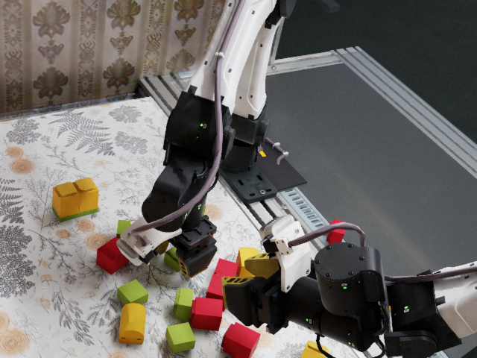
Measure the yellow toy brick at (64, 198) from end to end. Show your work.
True size ≈ 5.2 cm
Edges: (61, 183), (69, 215)
Size in pixels = √((69 - 61)² + (215 - 183)²) = 33 px
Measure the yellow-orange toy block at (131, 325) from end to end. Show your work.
True size ≈ 5.4 cm
Edges: (130, 343), (134, 303)
Size in pixels = √((134 - 130)² + (343 - 303)²) = 40 px
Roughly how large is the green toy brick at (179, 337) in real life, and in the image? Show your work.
True size ≈ 3.7 cm
Edges: (177, 324), (183, 351)
Size in pixels = √((183 - 177)² + (351 - 324)²) = 28 px
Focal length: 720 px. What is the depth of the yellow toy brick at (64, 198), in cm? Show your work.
Depth = focal length × true size / size in pixels = 720 × 5.2 / 33 = 113.5 cm
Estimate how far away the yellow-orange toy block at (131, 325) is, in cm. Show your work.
Depth = focal length × true size / size in pixels = 720 × 5.4 / 40 = 97.2 cm
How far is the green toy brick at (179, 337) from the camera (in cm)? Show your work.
Depth = focal length × true size / size in pixels = 720 × 3.7 / 28 = 95.1 cm
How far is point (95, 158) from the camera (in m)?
1.271
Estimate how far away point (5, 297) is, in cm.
100.4
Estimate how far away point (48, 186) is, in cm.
119.4
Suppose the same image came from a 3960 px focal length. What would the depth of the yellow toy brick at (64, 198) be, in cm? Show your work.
Depth = focal length × true size / size in pixels = 3960 × 5.2 / 33 = 624.0 cm
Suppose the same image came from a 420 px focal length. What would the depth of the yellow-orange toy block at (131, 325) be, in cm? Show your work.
Depth = focal length × true size / size in pixels = 420 × 5.4 / 40 = 56.7 cm
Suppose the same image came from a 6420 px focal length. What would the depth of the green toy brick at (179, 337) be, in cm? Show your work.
Depth = focal length × true size / size in pixels = 6420 × 3.7 / 28 = 848.4 cm
